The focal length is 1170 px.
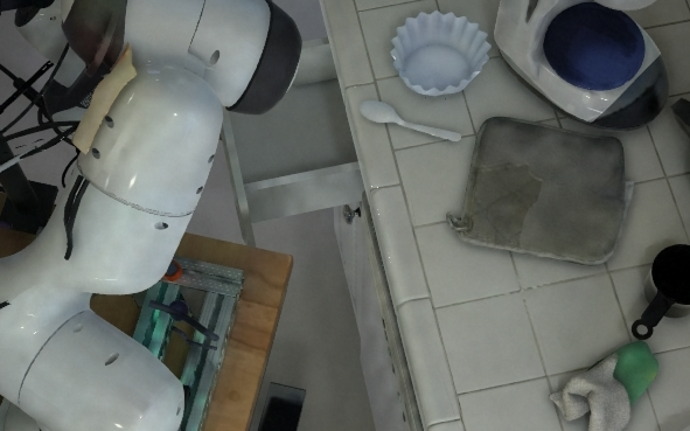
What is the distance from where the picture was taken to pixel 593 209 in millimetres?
1471

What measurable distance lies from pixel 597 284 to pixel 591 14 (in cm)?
36.4

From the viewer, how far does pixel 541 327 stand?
1423mm

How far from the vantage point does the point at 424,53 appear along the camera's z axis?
1.585 meters

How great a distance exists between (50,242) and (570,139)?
756mm

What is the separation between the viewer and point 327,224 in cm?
248.4

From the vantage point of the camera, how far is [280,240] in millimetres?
2471

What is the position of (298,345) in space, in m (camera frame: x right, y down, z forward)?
(-0.095, 0.264, 2.374)

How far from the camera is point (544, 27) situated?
59.77 inches

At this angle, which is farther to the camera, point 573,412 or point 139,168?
point 573,412

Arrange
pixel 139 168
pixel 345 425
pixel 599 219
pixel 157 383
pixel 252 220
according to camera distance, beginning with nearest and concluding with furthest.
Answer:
pixel 139 168
pixel 157 383
pixel 599 219
pixel 252 220
pixel 345 425

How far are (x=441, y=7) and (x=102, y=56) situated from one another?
732 mm

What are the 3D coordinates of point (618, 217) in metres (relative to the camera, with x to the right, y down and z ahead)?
(0.344, 0.003, 1.471)

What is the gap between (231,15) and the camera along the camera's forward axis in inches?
40.19

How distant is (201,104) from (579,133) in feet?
2.297

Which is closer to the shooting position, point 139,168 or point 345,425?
point 139,168

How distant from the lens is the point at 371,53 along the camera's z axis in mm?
1588
